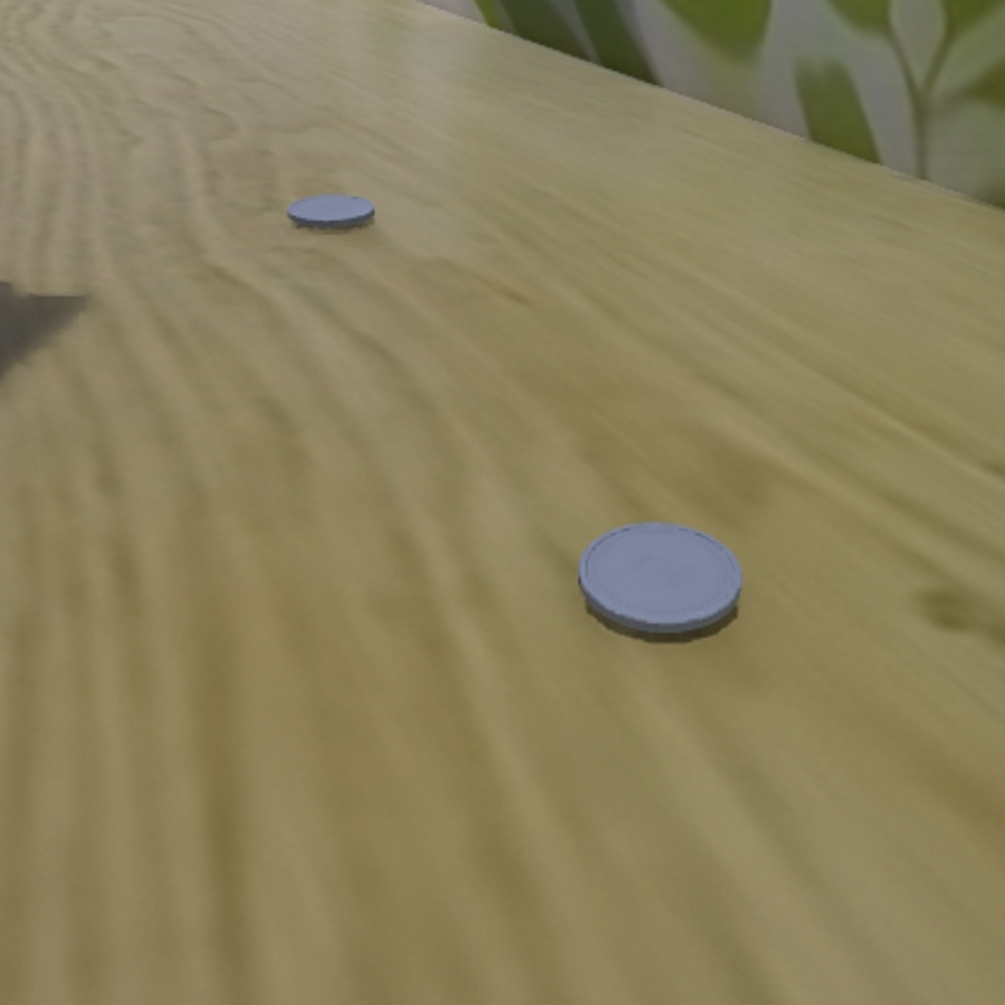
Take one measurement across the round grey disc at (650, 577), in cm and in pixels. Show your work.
True size: about 1.9 cm
Opposite edges: (578, 577), (741, 577)
Size in the image = 741 - 578 = 163 px
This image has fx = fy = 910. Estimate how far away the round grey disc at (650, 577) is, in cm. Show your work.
Distance from the camera = focal length * true size / size in the image = 910 * 1.9 / 163 = 10.6 cm
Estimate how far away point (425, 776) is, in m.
0.086
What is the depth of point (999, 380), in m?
0.160
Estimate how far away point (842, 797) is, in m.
0.086
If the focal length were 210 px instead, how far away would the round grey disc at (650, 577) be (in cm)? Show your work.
Distance from the camera = focal length * true size / size in the image = 210 * 1.9 / 163 = 2.4 cm
